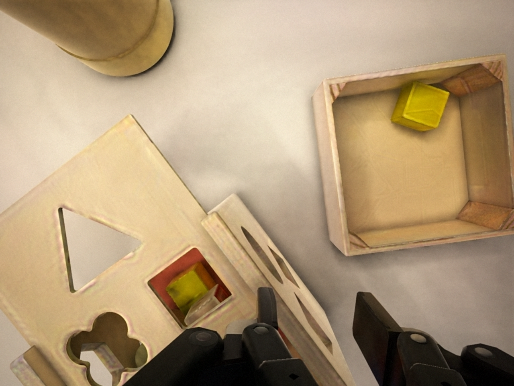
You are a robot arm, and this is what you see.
- Check whether the yellow block seen at 423,101 sits less than 40 centimetres away from the jaw tips. True or false?
- True
- How far do I need to slide sideways to line up with the point at 335,228, in centimetres? Reply in plain English.
- Estimate: 4 centimetres to the right.
- What's the left-right separation from the fingertips to the point at 396,295, in centimetres? Reply in plain English.
- Something like 11 centimetres to the right.
- So if I just push forward from here, do I pass within 1 centimetre of the point at 256,290? True or false?
- False
- Tell me the along-axis distance from the gripper's tips to the point at 256,290. I need it in centimetres. Reply in plain English.
- 2 centimetres.
- Please report the distance between the lens and the point at 335,228. I need it in centimetres. Reply in plain English.
- It's roughly 29 centimetres from the lens.
- Please estimate how far the point at 396,295 lies ahead of the gripper tips along its pointing axis. I need it in centimetres. Reply in plain English.
- 16 centimetres more.
